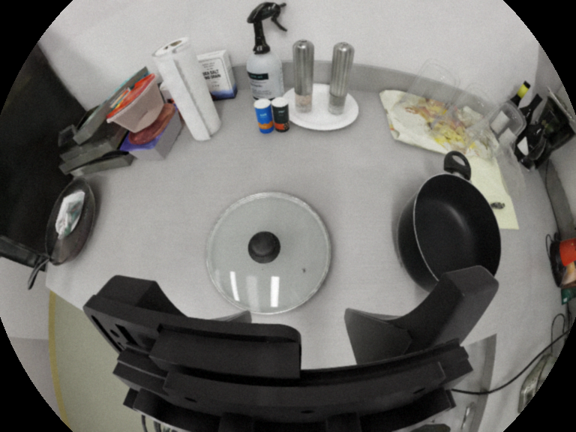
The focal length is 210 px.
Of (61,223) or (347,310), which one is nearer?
(347,310)

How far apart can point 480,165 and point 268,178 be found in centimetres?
67.2

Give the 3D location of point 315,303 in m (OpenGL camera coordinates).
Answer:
(0.051, -0.162, -0.364)

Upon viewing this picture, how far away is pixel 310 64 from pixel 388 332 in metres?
0.520

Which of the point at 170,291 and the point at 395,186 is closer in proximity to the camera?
the point at 170,291

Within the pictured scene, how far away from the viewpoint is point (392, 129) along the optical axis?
0.516 metres

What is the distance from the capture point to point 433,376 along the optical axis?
2.2cm

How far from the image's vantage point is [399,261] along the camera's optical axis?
0.383 metres

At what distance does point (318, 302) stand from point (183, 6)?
0.816 m

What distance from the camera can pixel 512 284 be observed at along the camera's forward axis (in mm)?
321

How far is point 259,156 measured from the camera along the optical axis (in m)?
0.496

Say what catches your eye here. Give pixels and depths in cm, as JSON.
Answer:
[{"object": "mill", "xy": [337, 105], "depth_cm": 50.5}, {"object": "clear cup", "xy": [428, 97], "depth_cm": 38.9}, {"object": "black small shaker", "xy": [281, 114], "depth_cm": 46.4}, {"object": "black pot", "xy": [432, 241], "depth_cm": 38.8}, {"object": "spray bottle", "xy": [265, 74], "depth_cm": 47.2}, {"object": "glass lid", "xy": [270, 238], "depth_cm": 35.7}]

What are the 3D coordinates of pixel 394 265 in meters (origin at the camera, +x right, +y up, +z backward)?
(0.214, -0.101, -0.380)

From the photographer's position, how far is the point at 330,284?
1.232 feet

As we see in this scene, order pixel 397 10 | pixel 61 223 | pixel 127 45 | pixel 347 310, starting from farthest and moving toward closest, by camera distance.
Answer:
pixel 61 223 > pixel 127 45 > pixel 397 10 > pixel 347 310

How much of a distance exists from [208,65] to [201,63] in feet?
0.073

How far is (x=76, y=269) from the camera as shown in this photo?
1.310 feet

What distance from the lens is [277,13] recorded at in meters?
0.355
